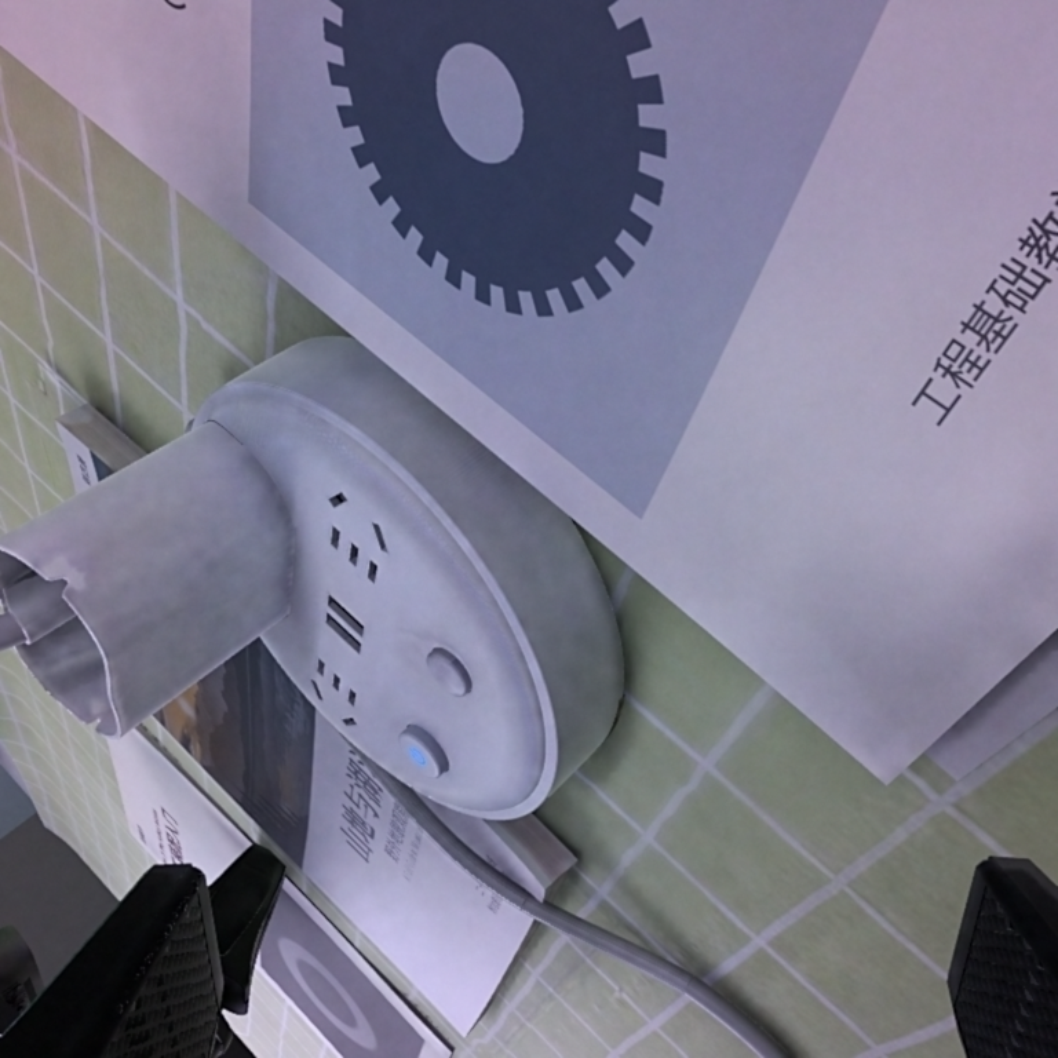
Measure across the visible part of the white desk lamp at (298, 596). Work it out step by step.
True size ≈ 12.7 cm
Endpoints: (136, 461), (544, 801)
Apparent size = √((544 − 136)² + (801 − 461)²) = 531 px
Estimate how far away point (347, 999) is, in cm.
61.7
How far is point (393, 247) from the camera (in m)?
0.199
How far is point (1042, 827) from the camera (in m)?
0.200
